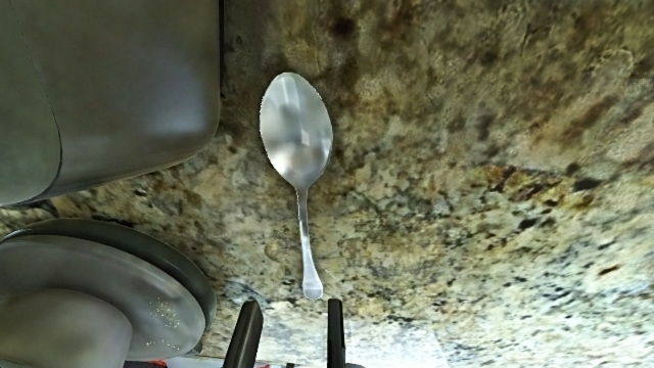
the spot at pixel <561, 290> / the silver spoon at <304, 129> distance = 29.0 cm
the spot at pixel <200, 285> / the spot at pixel <265, 358> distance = 17.1 cm
the spot at pixel <184, 118> / the spot at pixel <263, 227> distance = 10.2 cm
the spot at pixel <295, 71> / the spot at pixel <545, 269> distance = 26.6 cm
the silver spoon at <304, 129> depth estimate = 11.4 cm
the spot at pixel <184, 118> vs the spot at pixel <295, 71> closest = the spot at pixel <184, 118>
distance from camera to the spot at pixel <561, 290> = 18.6 cm
closer to viewer the spot at pixel <265, 358> vs the spot at pixel <263, 227> = the spot at pixel <263, 227>
